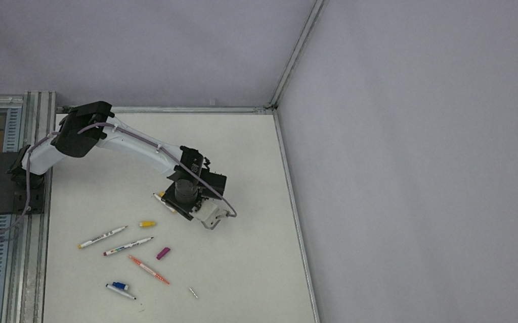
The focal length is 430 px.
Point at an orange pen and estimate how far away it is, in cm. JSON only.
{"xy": [145, 266], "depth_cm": 116.2}
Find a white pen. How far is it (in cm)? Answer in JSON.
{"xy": [86, 243], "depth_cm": 115.2}
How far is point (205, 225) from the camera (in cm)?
112.1
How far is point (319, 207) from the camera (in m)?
1.249
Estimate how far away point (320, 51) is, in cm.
121.1
